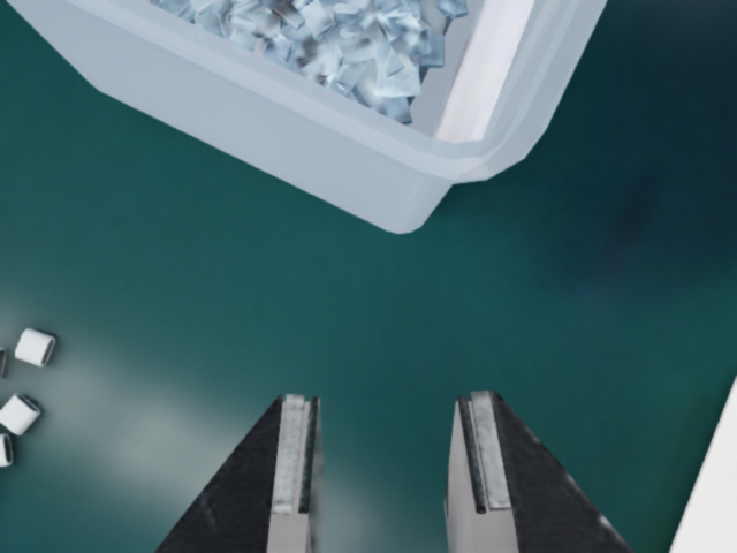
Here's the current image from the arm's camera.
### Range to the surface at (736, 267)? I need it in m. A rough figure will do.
0.26 m.

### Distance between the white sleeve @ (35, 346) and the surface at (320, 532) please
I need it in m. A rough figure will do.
0.17 m.

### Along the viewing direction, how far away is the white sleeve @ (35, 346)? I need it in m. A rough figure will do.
0.25 m.

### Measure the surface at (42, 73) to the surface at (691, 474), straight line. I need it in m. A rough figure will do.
0.27 m.

